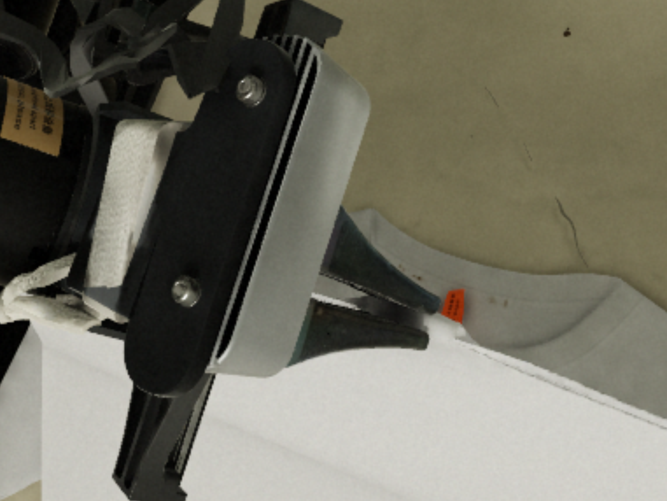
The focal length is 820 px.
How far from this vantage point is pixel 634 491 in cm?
33.9

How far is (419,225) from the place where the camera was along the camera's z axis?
25.41 inches

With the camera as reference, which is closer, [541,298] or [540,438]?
[540,438]

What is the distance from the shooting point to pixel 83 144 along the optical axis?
0.704ft

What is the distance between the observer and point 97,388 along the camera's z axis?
0.491 meters

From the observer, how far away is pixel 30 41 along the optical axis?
0.178 meters

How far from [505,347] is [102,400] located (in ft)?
0.926

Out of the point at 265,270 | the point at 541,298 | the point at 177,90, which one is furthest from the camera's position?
the point at 177,90

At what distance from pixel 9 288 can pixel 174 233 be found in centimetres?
5.4

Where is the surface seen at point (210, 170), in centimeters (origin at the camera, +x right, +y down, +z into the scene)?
(-2.7, -1.7, 17.7)

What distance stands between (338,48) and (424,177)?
0.149 metres

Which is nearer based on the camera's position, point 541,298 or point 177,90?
point 541,298

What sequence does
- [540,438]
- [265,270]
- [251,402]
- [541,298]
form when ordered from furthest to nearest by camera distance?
[541,298], [251,402], [540,438], [265,270]

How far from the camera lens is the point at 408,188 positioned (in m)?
0.660

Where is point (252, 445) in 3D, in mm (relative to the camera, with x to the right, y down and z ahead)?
(-46, 112, 465)

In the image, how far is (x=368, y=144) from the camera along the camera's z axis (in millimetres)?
680

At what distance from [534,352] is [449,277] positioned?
0.081 m

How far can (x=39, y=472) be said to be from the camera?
22.99 inches

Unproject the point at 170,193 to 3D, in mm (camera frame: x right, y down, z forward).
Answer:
(-37, -13, 183)

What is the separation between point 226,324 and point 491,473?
245mm

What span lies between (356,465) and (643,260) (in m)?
0.295

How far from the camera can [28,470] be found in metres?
0.585
